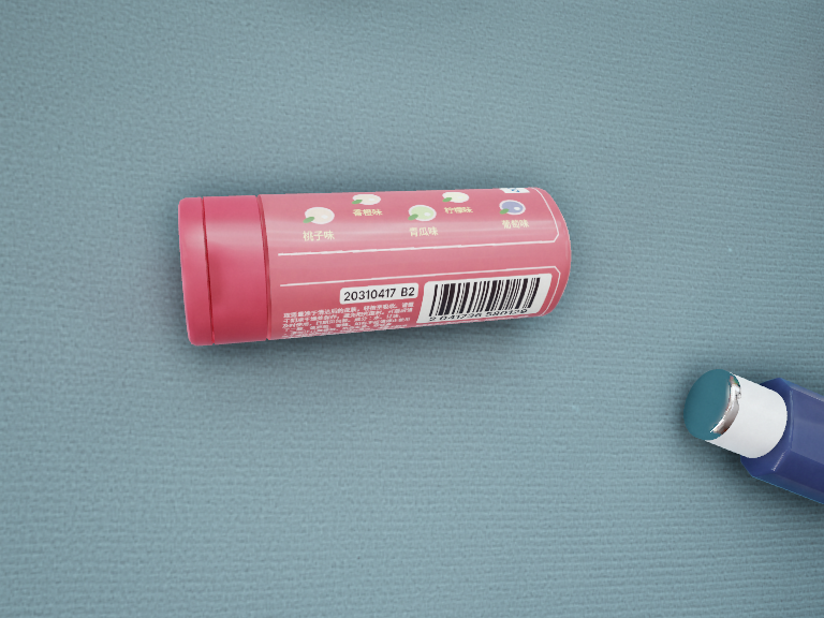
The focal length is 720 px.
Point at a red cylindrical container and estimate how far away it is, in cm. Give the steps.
Position in the image: (476, 255)
Endpoints: (267, 267), (570, 243)
Size in pixels = √((570 − 267)² + (267 − 243)²) = 304 px
Real size ≈ 7.2 cm
Distance = focal length × real size / size in pixels = 720 × 7.2 / 304 = 17.1 cm
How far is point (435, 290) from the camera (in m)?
0.17
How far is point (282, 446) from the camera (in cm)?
18.3
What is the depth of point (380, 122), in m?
0.20
